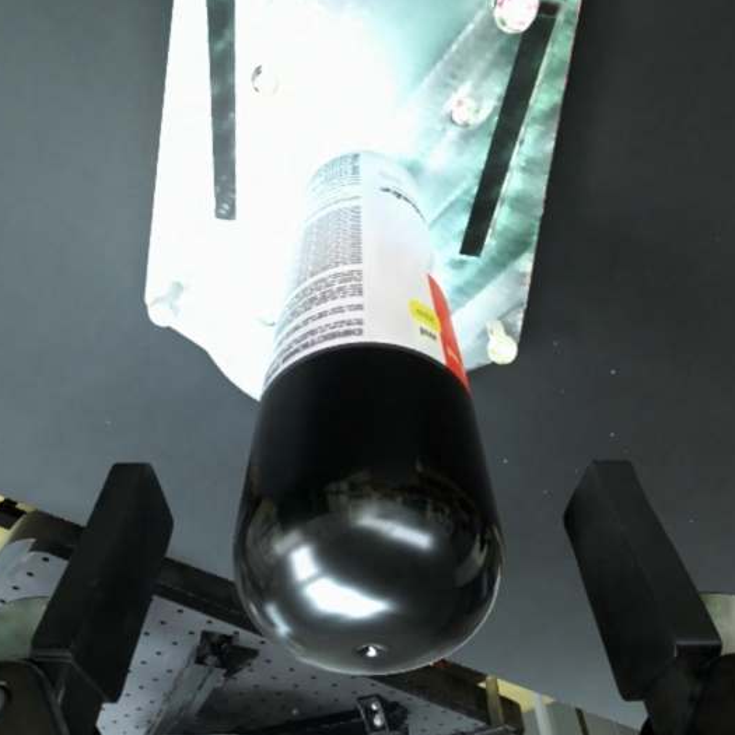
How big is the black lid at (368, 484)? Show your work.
Actual size ~ 6.2 cm
Opposite edges: (368, 341), (368, 674)
Apparent size = 674 - 341 = 333 px
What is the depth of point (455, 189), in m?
0.224
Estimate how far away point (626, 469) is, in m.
0.100
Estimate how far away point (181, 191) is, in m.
0.223
